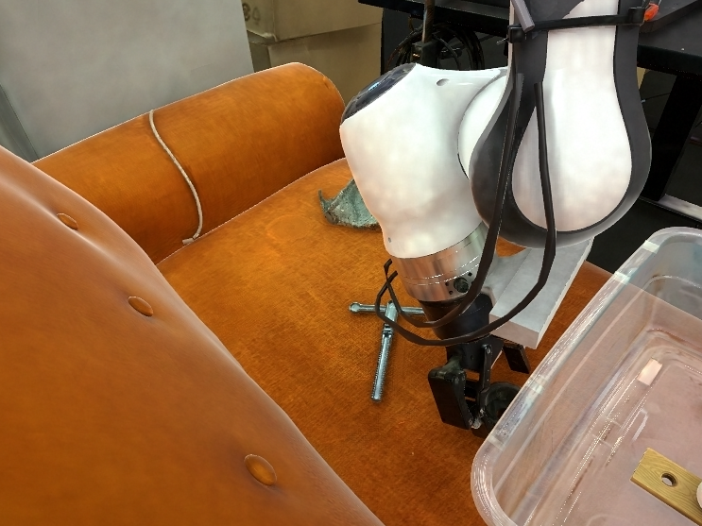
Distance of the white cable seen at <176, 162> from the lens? approximately 774 mm
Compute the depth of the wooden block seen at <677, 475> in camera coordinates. approximately 449 mm
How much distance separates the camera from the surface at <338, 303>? approximately 671 mm
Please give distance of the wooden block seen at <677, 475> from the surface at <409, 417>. approximately 254 mm
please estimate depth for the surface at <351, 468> approximately 506 mm
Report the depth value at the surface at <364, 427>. approximately 535 mm
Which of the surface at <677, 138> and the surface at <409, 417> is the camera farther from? the surface at <677, 138>
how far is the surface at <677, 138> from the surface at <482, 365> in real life approximately 1246 mm
